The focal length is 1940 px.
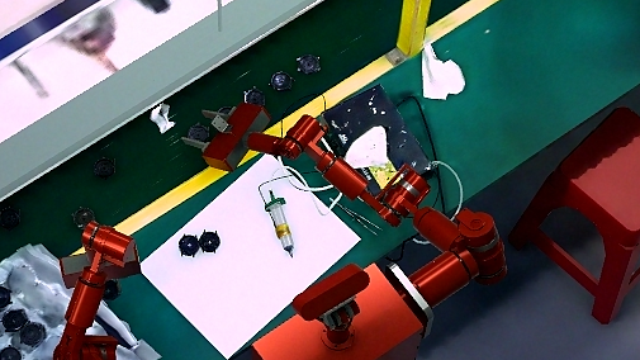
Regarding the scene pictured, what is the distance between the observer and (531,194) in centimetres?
530.6

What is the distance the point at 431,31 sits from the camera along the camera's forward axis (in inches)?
183.52

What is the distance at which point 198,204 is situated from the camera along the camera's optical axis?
4456mm

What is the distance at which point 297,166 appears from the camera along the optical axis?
450.3cm

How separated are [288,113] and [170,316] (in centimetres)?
57.8

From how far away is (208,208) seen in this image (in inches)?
175.19

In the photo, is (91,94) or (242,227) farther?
(242,227)

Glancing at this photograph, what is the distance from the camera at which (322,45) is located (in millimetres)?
4647

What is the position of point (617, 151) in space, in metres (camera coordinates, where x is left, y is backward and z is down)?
(-0.747, -4.859, -0.072)

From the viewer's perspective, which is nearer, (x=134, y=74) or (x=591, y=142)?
(x=134, y=74)

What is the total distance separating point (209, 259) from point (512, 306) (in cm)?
109.8

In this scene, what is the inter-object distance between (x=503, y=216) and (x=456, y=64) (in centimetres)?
77.0

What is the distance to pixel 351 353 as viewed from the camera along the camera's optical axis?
3843mm

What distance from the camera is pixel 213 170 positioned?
449.1 cm

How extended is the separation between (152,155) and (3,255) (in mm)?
418

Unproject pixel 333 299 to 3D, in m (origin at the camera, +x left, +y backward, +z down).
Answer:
(-0.027, -3.711, 0.230)
